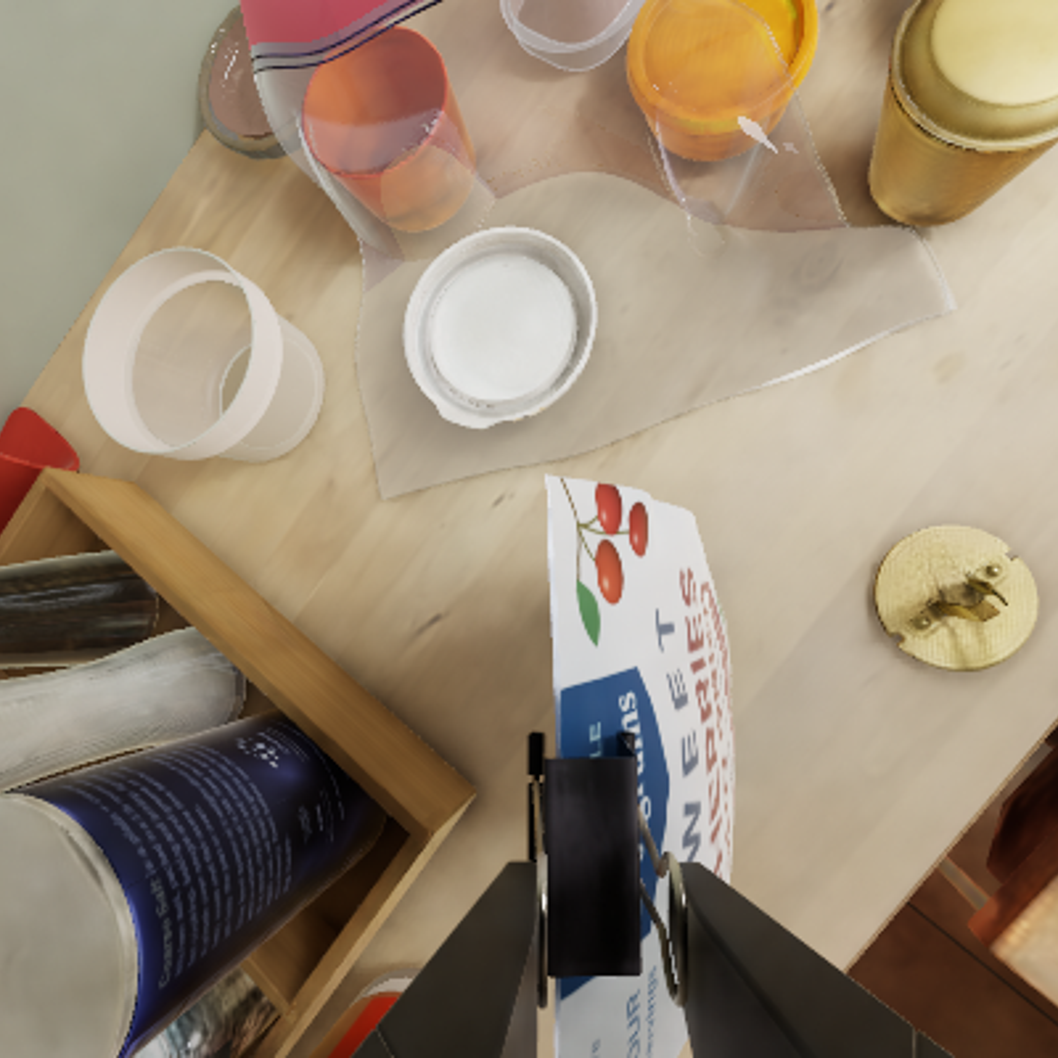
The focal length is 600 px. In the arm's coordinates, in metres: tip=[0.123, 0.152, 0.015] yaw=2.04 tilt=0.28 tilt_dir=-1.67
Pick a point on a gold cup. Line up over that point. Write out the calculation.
Gold cup: at (932, 181)
Spot straight below the gripper: (605, 868)
Gap right in the picture ≈ 0.107 m
Gap up in the picture ≈ 0.195 m
Picture right, in the arm's axes = (cos(yaw), sin(yaw)) = (cos(2.04), sin(2.04)) = (-0.452, 0.892)
Picture up, in the arm's axes = (-sin(yaw), cos(yaw)) = (-0.892, -0.452)
Move = gap right × picture right + gap up × picture up = 0.107 × (-0.452, 0.892) + 0.195 × (-0.892, -0.452) = (-0.222, 0.007) m
Goal = tip + move = (0.123, 0.152) + (-0.222, 0.007) = (-0.099, 0.159) m
Distance to move = √((-0.222)² + 0.007²) = 0.222 m
Lined up before the move (within 0.02 m)? 0.222 ≥ 0.02, so no
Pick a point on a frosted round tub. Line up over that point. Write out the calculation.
Frosted round tub: at (239, 368)
Spot straight below the gripper: (605, 868)
Gap right in the picture ≈ -0.229 m
Gap up in the picture ≈ 0.163 m
Picture right, in the arm's axes = (cos(yaw), sin(yaw)) = (cos(2.04), sin(2.04)) = (-0.452, 0.892)
Picture up, in the arm's axes = (-sin(yaw), cos(yaw)) = (-0.892, -0.452)
Move = gap right × picture right + gap up × picture up = -0.229 × (-0.452, 0.892) + 0.163 × (-0.892, -0.452) = (-0.042, -0.278) m
Goal = tip + move = (0.123, 0.152) + (-0.042, -0.278) = (0.081, -0.126) m
Distance to move = √((-0.042)² + (-0.278)²) = 0.281 m
Lined up before the move (within 0.02 m)? 0.281 ≥ 0.02, so no
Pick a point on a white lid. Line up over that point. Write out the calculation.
White lid: at (511, 345)
Spot straight below the gripper: (605, 868)
Gap right in the picture ≈ -0.065 m
Gap up in the picture ≈ 0.156 m
Picture right, in the arm's axes = (cos(yaw), sin(yaw)) = (cos(2.04), sin(2.04)) = (-0.452, 0.892)
Picture up, in the arm's axes = (-sin(yaw), cos(yaw)) = (-0.892, -0.452)
Move = gap right × picture right + gap up × picture up = -0.065 × (-0.452, 0.892) + 0.156 × (-0.892, -0.452) = (-0.110, -0.128) m
Goal = tip + move = (0.123, 0.152) + (-0.110, -0.128) = (0.013, 0.024) m
Distance to move = √((-0.110)² + (-0.128)²) = 0.169 m
Lined up before the move (within 0.02 m)? 0.169 ≥ 0.02, so no
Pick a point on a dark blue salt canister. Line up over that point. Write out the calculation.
Dark blue salt canister: at (199, 895)
Spot straight below the gripper: (605, 868)
Gap right in the picture ≈ -0.128 m
Gap up in the picture ≈ -0.048 m
Picture right, in the arm's axes = (cos(yaw), sin(yaw)) = (cos(2.04), sin(2.04)) = (-0.452, 0.892)
Picture up, in the arm's axes = (-sin(yaw), cos(yaw)) = (-0.892, -0.452)
Move = gap right × picture right + gap up × picture up = -0.128 × (-0.452, 0.892) + (-0.048) × (-0.892, -0.452) = (0.101, -0.092) m
Goal = tip + move = (0.123, 0.152) + (0.101, -0.092) = (0.224, 0.060) m
Distance to move = √(0.101² + (-0.092)²) = 0.137 m
Lined up before the move (within 0.02 m)? 0.137 ≥ 0.02, so no
